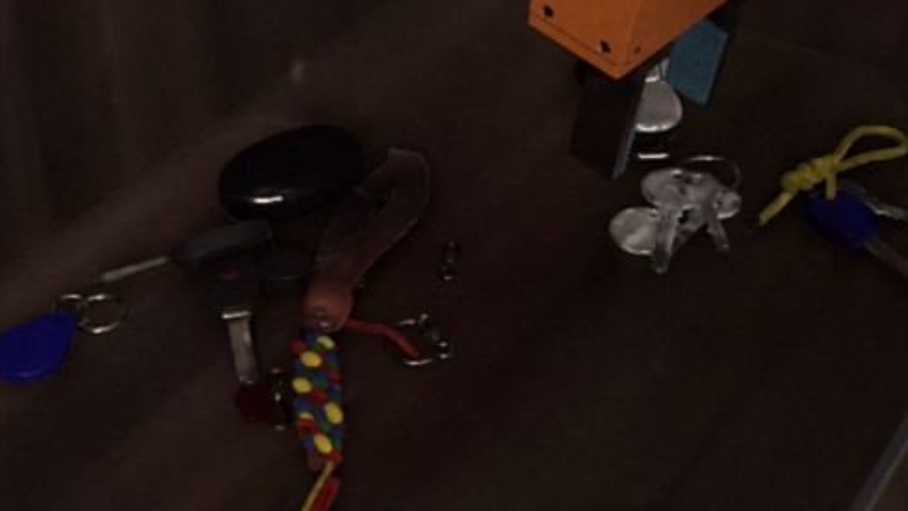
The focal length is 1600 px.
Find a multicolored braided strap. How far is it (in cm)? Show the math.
Location: (320, 393)
Edges: (297, 424), (345, 421)
Size in pixels = √((345 - 297)² + (424 - 421)²) = 48 px
Physical size ≈ 1.8 cm
Depth = focal length × physical size / size in pixels = 1600 × 1.8 / 48 = 60.0 cm
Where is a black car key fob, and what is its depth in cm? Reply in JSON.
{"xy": [325, 160], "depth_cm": 70.9}
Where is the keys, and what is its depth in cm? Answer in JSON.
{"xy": [830, 216], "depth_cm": 70.0}
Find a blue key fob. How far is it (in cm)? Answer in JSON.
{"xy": [43, 344], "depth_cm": 62.9}
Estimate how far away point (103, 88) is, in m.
0.70
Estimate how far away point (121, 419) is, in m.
0.60
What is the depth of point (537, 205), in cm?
72.0
